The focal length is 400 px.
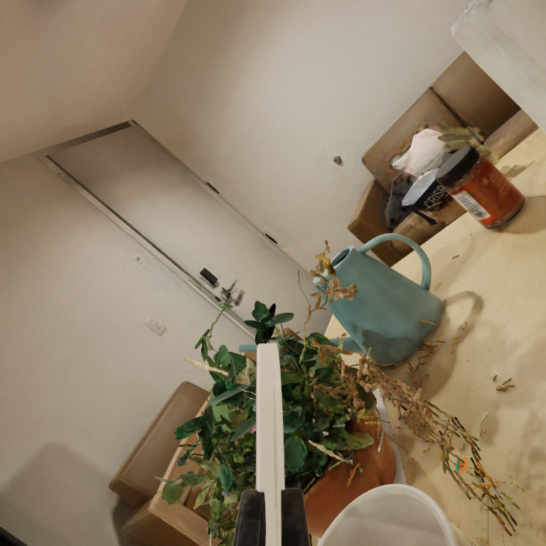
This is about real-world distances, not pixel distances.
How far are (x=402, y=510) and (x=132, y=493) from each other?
172.9 centimetres

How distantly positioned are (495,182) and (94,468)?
6.181ft

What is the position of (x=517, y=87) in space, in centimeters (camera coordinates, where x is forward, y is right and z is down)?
(35.9, 22.0, -16.7)

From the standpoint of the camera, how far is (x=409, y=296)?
1.966 ft

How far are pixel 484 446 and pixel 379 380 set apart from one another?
149 mm

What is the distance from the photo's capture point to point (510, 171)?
1627mm

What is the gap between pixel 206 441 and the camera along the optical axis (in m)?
0.35

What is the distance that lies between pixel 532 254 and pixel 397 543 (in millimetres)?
461

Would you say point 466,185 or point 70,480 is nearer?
point 466,185

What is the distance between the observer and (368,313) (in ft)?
1.96

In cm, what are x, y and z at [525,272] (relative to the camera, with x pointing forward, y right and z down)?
(51.4, 32.5, 0.0)

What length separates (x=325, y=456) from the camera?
1.116 feet

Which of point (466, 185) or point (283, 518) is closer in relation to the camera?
point (283, 518)

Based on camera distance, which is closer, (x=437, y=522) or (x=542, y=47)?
(x=437, y=522)

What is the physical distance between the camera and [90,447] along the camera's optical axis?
1.79 m

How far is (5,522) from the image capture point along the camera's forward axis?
1.48 m

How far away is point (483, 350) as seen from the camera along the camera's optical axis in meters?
0.47
